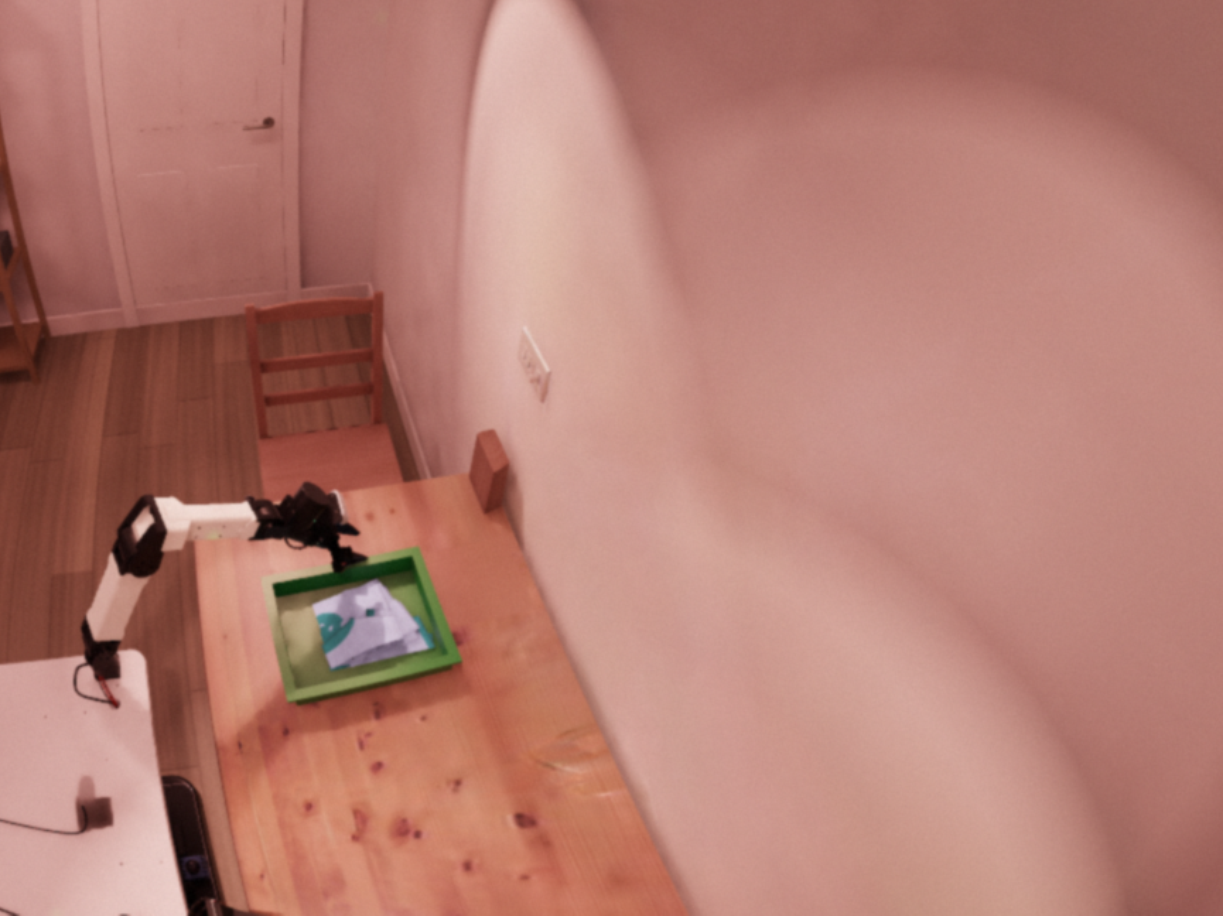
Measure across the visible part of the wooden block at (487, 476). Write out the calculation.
True size ≈ 18.6 cm
Edges: (481, 507), (496, 434)
Size in the image = √((496 − 481)² + (507 − 434)²) = 75 px
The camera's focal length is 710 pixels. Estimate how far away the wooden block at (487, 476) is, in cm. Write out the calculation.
Depth = focal length × true size ÷ size in the image = 710 × 18.6 ÷ 75 = 176.1 cm
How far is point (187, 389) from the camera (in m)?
2.753
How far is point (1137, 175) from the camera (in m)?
0.366
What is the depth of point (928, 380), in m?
0.576
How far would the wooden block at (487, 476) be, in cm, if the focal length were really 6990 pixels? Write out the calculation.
Depth = focal length × true size ÷ size in the image = 6990 × 18.6 ÷ 75 = 1733.5 cm
